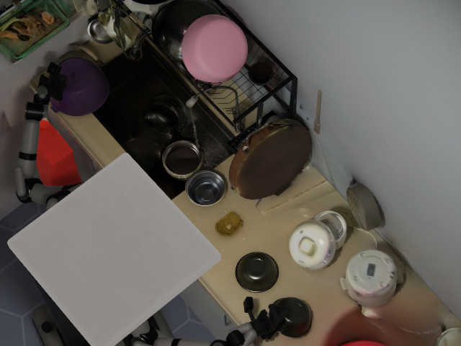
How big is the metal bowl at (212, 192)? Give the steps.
Physical size ≈ 14.4 cm
Edge pixels: (187, 196), (223, 178)
Apparent size = √((223 − 187)² + (196 − 178)²) = 40 px
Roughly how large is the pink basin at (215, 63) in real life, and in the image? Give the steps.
Physical size ≈ 22.1 cm
Edge pixels: (190, 25), (237, 73)
Apparent size = √((237 − 190)² + (73 − 25)²) = 67 px
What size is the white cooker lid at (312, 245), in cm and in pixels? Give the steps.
Physical size ≈ 17.1 cm
Edge pixels: (298, 225), (326, 265)
Apparent size = √((326 − 298)² + (265 − 225)²) = 49 px
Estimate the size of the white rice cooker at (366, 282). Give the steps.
Physical size ≈ 19.8 cm
Edge pixels: (354, 301), (387, 255)
Apparent size = √((387 − 354)² + (301 − 255)²) = 57 px
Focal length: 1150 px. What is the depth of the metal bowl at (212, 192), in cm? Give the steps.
Distance from the camera = focal length × physical size / apparent size = 1150 × 14.4 / 40 = 414.0 cm
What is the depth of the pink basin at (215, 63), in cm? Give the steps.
Distance from the camera = focal length × physical size / apparent size = 1150 × 22.1 / 67 = 379.3 cm
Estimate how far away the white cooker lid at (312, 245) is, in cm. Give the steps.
Distance from the camera = focal length × physical size / apparent size = 1150 × 17.1 / 49 = 401.3 cm
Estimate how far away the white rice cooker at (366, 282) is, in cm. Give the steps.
Distance from the camera = focal length × physical size / apparent size = 1150 × 19.8 / 57 = 399.5 cm
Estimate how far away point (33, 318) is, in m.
4.698
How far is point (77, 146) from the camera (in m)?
4.616
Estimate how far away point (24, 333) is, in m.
4.842
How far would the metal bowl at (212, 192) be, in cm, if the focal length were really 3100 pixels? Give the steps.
Distance from the camera = focal length × physical size / apparent size = 3100 × 14.4 / 40 = 1116.0 cm
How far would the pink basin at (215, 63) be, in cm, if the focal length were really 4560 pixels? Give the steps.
Distance from the camera = focal length × physical size / apparent size = 4560 × 22.1 / 67 = 1504.1 cm
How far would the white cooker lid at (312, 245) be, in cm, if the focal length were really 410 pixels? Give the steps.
Distance from the camera = focal length × physical size / apparent size = 410 × 17.1 / 49 = 143.1 cm
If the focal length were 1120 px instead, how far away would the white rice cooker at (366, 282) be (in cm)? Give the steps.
Distance from the camera = focal length × physical size / apparent size = 1120 × 19.8 / 57 = 389.1 cm
